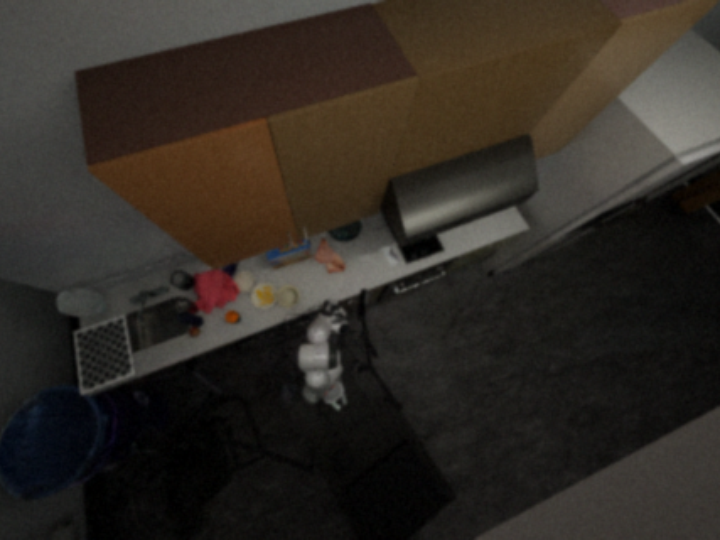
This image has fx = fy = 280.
i need the depth for the spot at (102, 343)
In meters, please.
Answer: 1.6 m from the camera.
i need the depth for the recycling bin at (78, 421)
In meters, please.
Answer: 1.8 m from the camera.
i need the depth for the translucent plastic water jug at (96, 304)
In meters, please.
Answer: 1.6 m from the camera.
i need the depth for the white grid board at (105, 346)
In meters, please.
Answer: 1.6 m from the camera.
i need the depth for the brown cabinet door at (322, 179)
In meters, please.
Answer: 1.1 m from the camera.
i need the depth for the spot at (469, 90)
In meters, please.
Answer: 1.0 m from the camera.
What depth does the camera see the spot at (300, 485) at, in meters?
Answer: Around 2.2 m.
